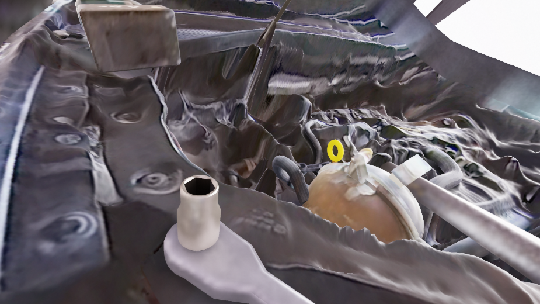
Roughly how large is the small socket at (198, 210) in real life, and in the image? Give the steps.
Physical size ≈ 3.9 cm
Opposite edges: (198, 174), (198, 250)
Size in the image = 250 − 174 = 76 px
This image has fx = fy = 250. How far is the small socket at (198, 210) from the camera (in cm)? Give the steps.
Distance = focal length × physical size / size in the image = 250 × 3.9 / 76 = 12.8 cm
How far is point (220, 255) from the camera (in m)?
0.130
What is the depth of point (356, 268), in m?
0.158
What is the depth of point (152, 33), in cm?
30.8
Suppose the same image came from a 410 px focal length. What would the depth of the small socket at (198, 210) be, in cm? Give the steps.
Distance = focal length × physical size / size in the image = 410 × 3.9 / 76 = 21.0 cm
